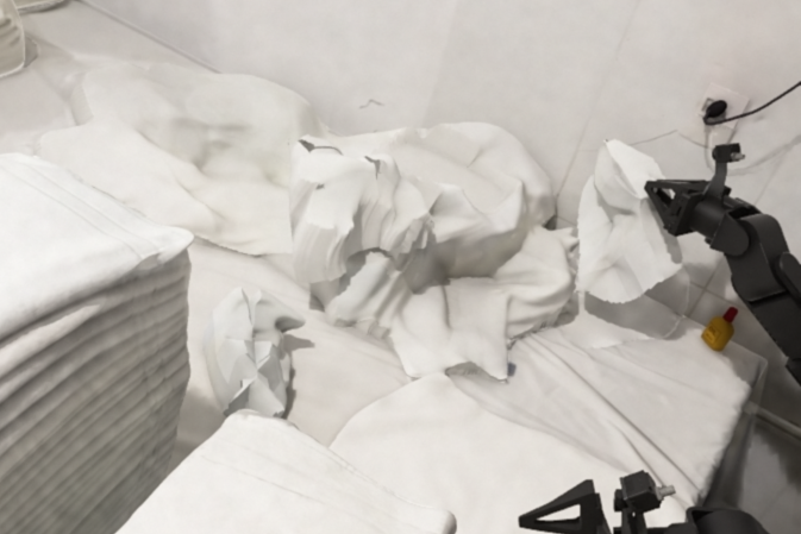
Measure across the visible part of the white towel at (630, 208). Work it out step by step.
Physical size ≈ 24.4 cm
Endpoints: (630, 146), (630, 300)
Size in the image = 300 − 146 = 154 px
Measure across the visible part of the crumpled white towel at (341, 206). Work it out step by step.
Physical size ≈ 20.7 cm
Endpoints: (289, 210), (423, 200)
Size in the image = √((423 − 289)² + (210 − 200)²) = 134 px
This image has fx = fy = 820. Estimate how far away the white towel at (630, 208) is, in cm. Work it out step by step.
Depth = focal length × physical size / size in the image = 820 × 24.4 / 154 = 129.9 cm
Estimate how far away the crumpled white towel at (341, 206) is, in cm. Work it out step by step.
Depth = focal length × physical size / size in the image = 820 × 20.7 / 134 = 126.7 cm
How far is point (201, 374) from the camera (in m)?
1.12
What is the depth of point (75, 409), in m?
0.64
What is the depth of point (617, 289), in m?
1.35
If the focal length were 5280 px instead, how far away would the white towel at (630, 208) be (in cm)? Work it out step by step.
Depth = focal length × physical size / size in the image = 5280 × 24.4 / 154 = 836.6 cm
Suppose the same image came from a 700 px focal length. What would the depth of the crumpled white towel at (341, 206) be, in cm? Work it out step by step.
Depth = focal length × physical size / size in the image = 700 × 20.7 / 134 = 108.1 cm
